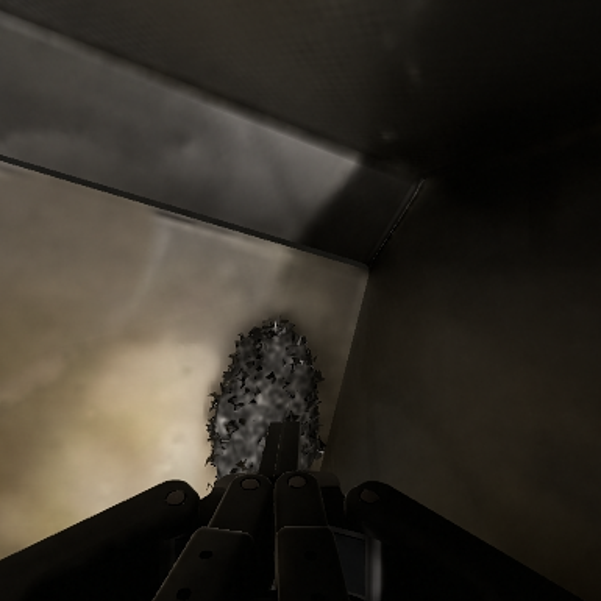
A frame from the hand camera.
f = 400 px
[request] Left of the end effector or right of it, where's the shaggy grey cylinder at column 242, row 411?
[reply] The shaggy grey cylinder at column 242, row 411? left.
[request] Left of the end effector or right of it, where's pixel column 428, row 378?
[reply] Pixel column 428, row 378? right.
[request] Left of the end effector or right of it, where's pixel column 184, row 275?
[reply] Pixel column 184, row 275? left.
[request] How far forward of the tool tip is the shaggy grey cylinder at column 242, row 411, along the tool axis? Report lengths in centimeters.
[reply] About 3.8 cm.
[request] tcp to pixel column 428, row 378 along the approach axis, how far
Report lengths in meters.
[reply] 0.015 m forward.
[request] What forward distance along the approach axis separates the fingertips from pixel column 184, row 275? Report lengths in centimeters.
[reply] 4.4 cm ahead.
